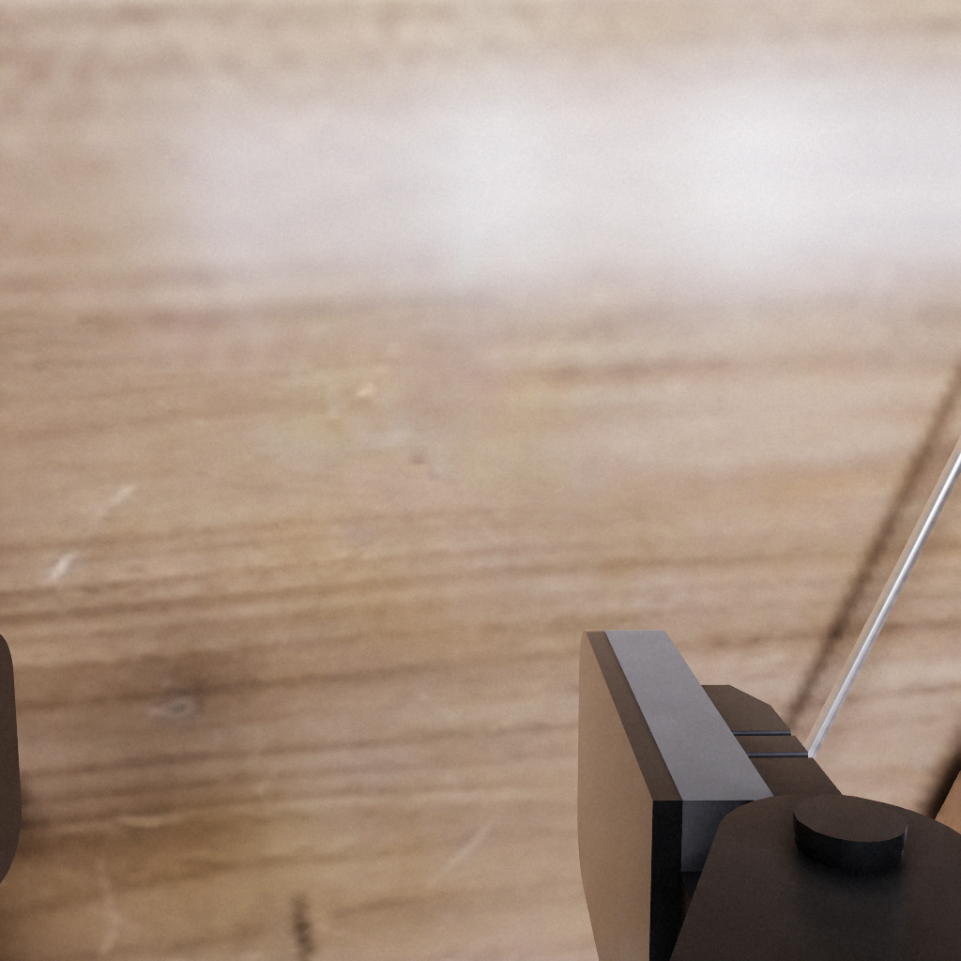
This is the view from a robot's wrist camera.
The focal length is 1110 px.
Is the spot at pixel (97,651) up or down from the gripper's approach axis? down
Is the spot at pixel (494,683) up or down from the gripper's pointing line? down
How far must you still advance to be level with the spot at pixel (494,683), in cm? 12.0 centimeters
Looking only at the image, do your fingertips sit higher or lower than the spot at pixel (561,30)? lower
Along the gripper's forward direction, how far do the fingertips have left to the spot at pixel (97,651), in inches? 4.6 inches
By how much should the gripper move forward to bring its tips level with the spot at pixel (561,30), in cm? 12.4 centimeters
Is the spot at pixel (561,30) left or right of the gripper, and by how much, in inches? 1.2 inches to the right
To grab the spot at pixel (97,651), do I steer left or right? left
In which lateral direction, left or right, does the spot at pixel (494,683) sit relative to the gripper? right
